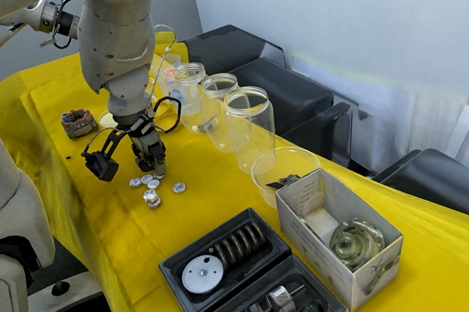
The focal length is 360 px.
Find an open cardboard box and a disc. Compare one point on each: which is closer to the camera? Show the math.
Open cardboard box: pixel (333, 200), depth ≈ 64.6 cm
Disc: pixel (205, 280), depth ≈ 56.7 cm
Comparison: 56.7 < 64.6
Closer to the camera: disc
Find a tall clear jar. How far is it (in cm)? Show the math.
Position in the image: (253, 122)
Edge pixels: (229, 135), (274, 122)
Span in pixels = sqrt((274 - 229)^2 + (135 - 122)^2) = 47 px
Physical span ≈ 9.6 cm
Distance = focal length * physical span / span in pixels = 360 * 9.6 / 47 = 73.5 cm
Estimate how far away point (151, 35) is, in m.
0.553
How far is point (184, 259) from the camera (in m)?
0.601
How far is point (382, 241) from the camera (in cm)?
54.2
